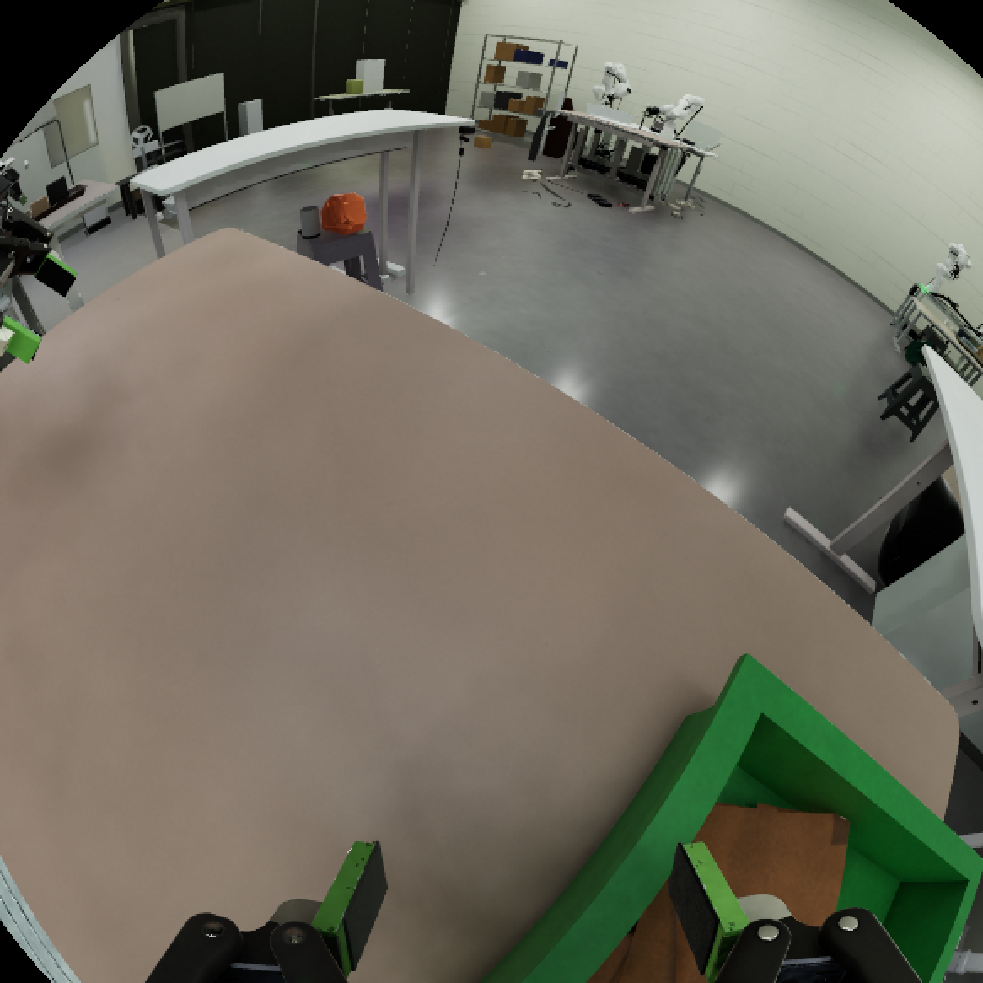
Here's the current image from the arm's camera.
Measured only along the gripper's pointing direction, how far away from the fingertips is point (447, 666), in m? 0.127 m.
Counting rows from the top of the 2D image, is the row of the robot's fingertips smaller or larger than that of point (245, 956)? Smaller.
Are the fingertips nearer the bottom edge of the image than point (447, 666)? Yes.
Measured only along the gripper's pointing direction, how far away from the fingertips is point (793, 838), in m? 0.072 m.
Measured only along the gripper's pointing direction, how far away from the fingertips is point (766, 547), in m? 0.214 m.
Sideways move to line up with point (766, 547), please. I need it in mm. 196 mm to the right.
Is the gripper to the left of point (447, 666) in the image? No.
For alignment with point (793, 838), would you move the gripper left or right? Right.
